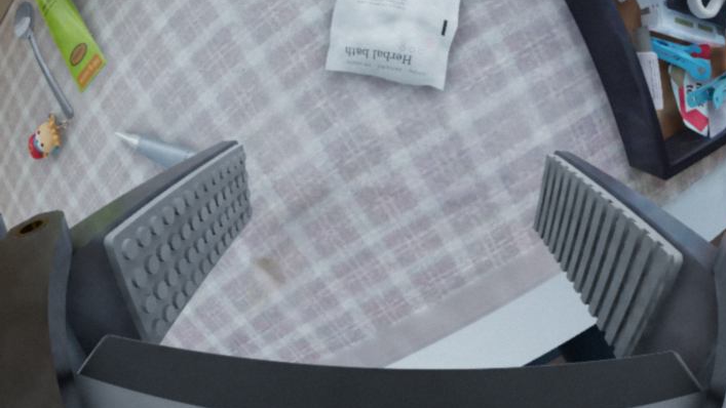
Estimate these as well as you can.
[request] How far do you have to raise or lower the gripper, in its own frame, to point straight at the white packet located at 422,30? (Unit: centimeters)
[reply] The TCP, moving up or down in the end effector's frame to center on the white packet located at 422,30, needs to go 5.1 centimeters up.
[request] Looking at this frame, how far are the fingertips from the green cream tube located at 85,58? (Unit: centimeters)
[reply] Approximately 31.8 centimeters.
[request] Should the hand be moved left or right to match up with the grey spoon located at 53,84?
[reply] Left.
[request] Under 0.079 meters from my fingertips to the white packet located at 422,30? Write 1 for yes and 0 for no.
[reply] 0
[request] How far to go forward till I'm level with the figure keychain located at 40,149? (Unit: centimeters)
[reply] Looks like 13.0 centimeters.
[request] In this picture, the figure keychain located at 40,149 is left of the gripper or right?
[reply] Left, as far as I can tell.
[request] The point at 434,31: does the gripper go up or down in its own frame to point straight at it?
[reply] In the tool frame, pointing straight at the point at 434,31 requires the gripper to move up.
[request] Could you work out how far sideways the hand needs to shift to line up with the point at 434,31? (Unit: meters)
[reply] 0.024 meters right to line up with the point at 434,31.
